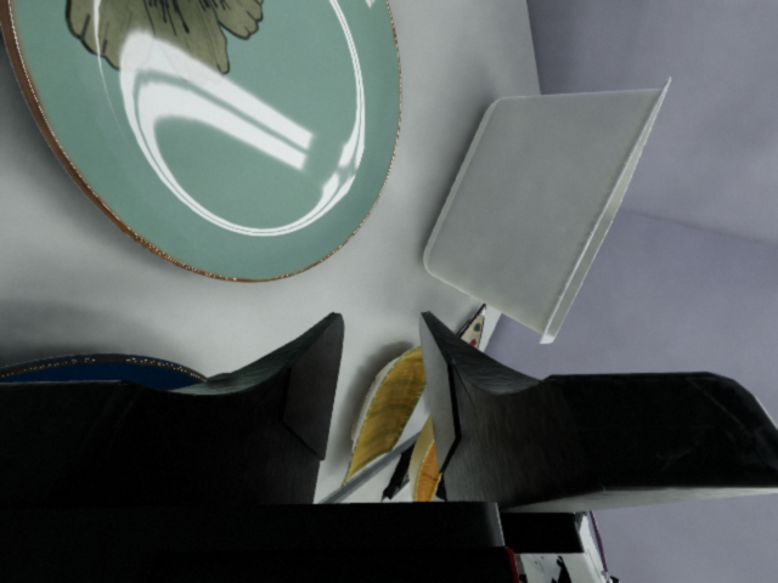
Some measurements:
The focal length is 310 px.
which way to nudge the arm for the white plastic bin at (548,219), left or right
Right

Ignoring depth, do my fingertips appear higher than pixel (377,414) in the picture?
Yes

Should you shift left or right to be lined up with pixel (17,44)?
Left

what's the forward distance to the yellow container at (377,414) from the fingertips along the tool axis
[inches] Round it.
2 inches

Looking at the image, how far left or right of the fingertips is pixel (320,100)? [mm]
36 millimetres to the left

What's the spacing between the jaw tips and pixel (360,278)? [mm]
178 millimetres

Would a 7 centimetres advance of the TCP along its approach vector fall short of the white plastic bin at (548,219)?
Yes

